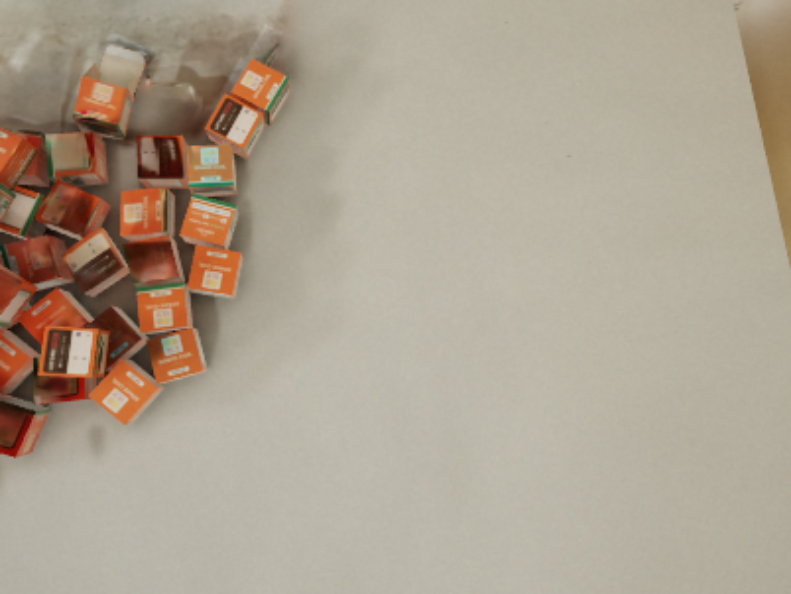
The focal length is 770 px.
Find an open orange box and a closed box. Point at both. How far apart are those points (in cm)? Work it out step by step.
Open orange box: at (113, 89), depth ≈ 84.3 cm
Closed box: at (156, 268), depth ≈ 82.6 cm
Gap in the image plane ≈ 20.4 cm
Depth gap = 84.3 − 82.6 = 1.7 cm
Straight-line distance = √(gap in the image plane² + depth gap²) = √(20.4² + 1.7²) = 20.5 cm
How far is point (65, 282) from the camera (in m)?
0.840
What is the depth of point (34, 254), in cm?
80.3
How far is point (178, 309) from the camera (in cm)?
82.4
